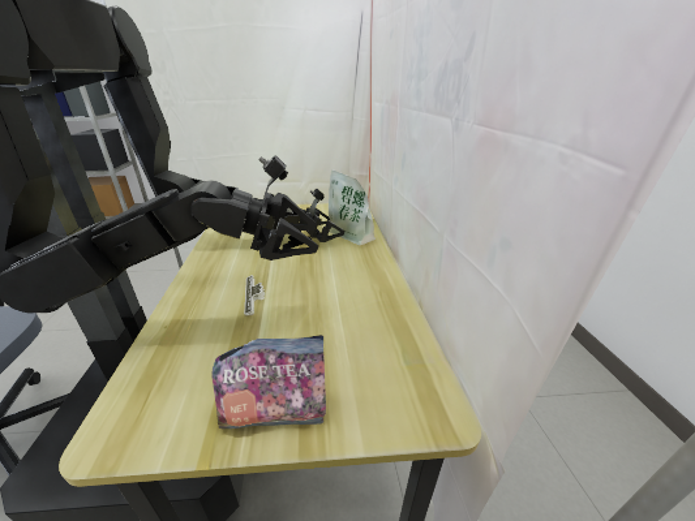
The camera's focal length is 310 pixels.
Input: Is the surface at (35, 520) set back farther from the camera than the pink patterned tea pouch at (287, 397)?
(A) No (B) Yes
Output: B
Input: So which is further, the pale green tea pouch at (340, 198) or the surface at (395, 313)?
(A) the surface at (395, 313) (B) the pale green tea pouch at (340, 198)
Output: B
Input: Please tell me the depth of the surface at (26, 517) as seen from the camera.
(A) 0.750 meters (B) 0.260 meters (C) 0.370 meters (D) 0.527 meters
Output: A
